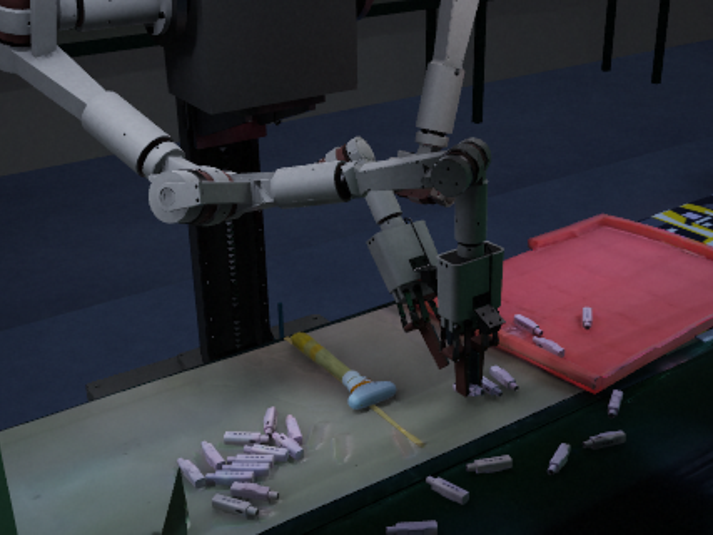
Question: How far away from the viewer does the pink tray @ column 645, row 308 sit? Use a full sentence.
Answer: Judging by eye, the pink tray @ column 645, row 308 is 1.53 m from the camera.

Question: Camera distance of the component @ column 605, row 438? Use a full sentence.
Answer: The camera is separated from the component @ column 605, row 438 by 1.22 m.

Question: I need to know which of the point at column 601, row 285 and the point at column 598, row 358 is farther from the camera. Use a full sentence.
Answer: Comparing the point at column 598, row 358 and the point at column 601, row 285, the more distant object is the point at column 601, row 285.

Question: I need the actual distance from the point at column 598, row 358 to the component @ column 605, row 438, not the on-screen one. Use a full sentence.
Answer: The direct distance between the point at column 598, row 358 and the component @ column 605, row 438 works out to 0.19 m.

